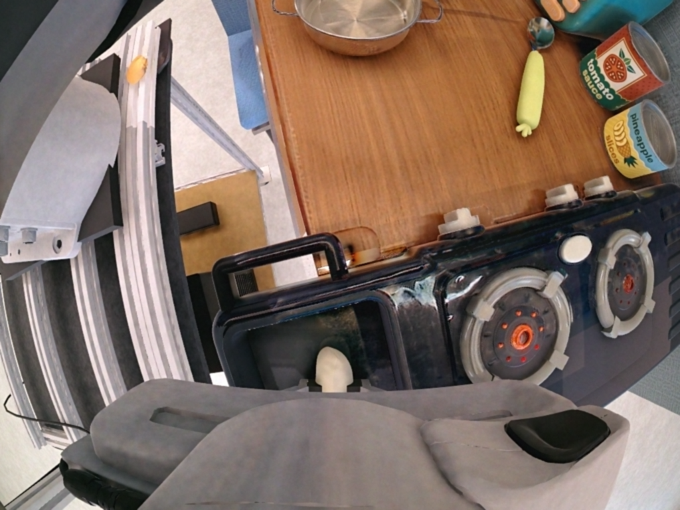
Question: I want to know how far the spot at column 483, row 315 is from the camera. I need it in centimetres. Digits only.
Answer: 15.0

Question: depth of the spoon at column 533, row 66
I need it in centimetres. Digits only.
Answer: 19.0

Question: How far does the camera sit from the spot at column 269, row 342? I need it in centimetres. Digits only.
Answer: 19.1

